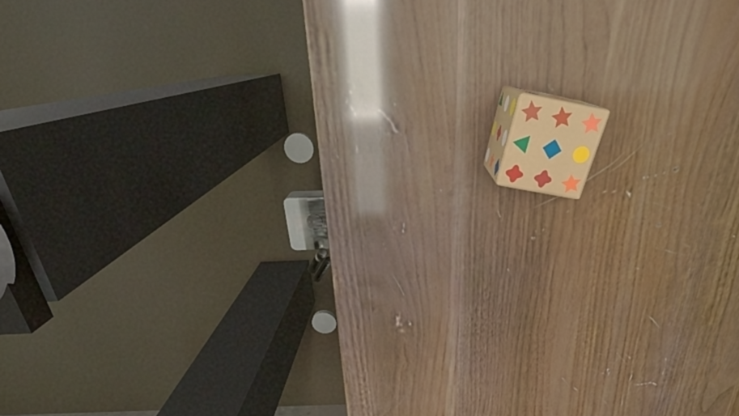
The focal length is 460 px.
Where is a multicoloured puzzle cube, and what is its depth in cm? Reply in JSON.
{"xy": [557, 134], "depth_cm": 28.0}
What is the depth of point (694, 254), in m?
0.382
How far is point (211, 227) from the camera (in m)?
1.283
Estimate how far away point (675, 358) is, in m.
0.429
